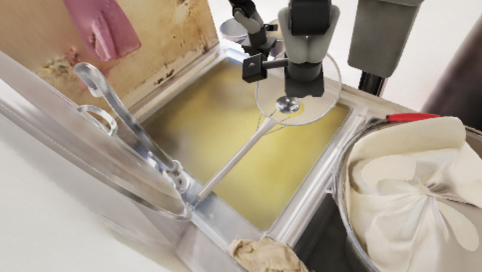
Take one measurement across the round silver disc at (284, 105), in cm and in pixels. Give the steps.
Physical size: about 7.4 cm
Edge pixels: (275, 105), (300, 105)
Size in pixels = 300 - 275 = 25 px
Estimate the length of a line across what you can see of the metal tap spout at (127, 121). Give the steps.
Physical size: about 21.7 cm
Edge pixels: (80, 63), (159, 160)
Size in pixels = sqrt((159 - 80)^2 + (160 - 63)^2) = 125 px
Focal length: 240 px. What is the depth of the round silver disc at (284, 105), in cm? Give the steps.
Depth = focal length * physical size / size in pixels = 240 * 7.4 / 25 = 71.0 cm
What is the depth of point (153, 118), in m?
0.752
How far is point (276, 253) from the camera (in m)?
0.433
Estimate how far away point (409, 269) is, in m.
0.365
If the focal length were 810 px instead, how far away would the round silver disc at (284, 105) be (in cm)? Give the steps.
Depth = focal length * physical size / size in pixels = 810 * 7.4 / 25 = 239.8 cm
